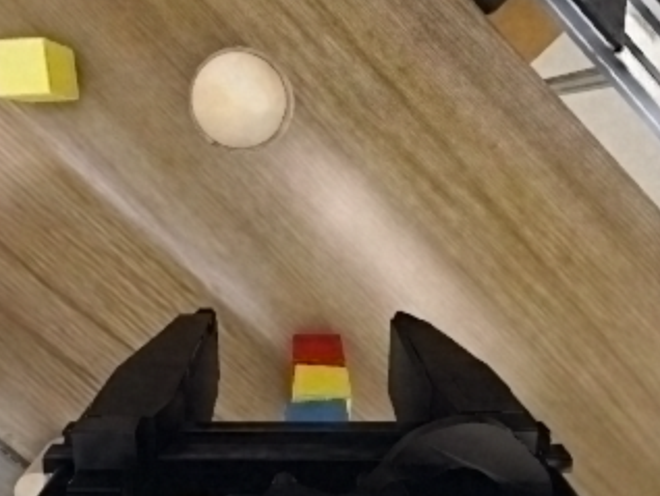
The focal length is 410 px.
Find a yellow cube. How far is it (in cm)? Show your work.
Location: (17, 69)
Edges: (33, 37), (33, 101)
Size in pixels = 101 - 37 = 64 px
Real size ≈ 3.2 cm
Distance = focal length × real size / size in pixels = 410 × 3.2 / 64 = 20.5 cm
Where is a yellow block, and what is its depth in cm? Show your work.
Location: (316, 382)
Edges: (292, 388), (350, 394)
Size in pixels = √((350 - 292)² + (394 - 388)²) = 58 px
Real size ≈ 2.9 cm
Distance = focal length × real size / size in pixels = 410 × 2.9 / 58 = 20.5 cm
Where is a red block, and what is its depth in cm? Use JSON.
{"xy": [331, 345], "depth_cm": 24.7}
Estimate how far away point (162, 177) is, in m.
0.249
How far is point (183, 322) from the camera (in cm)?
11.3
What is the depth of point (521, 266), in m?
0.254
